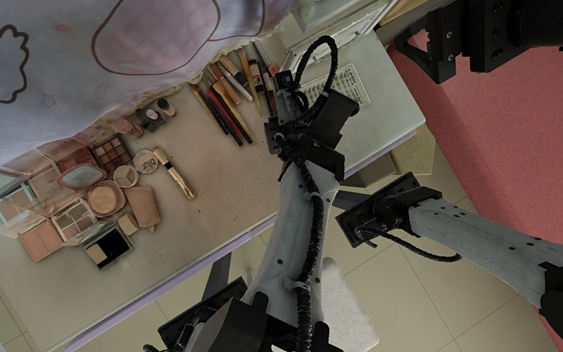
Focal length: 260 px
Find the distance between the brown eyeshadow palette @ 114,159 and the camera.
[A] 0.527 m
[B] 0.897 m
[A] 0.527 m
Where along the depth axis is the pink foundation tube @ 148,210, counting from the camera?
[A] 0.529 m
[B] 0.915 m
[A] 0.529 m
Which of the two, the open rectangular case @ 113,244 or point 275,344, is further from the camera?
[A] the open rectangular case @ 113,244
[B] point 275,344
[A] the open rectangular case @ 113,244
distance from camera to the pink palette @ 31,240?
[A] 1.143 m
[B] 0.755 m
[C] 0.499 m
[C] 0.499 m
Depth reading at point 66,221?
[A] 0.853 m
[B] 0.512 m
[B] 0.512 m
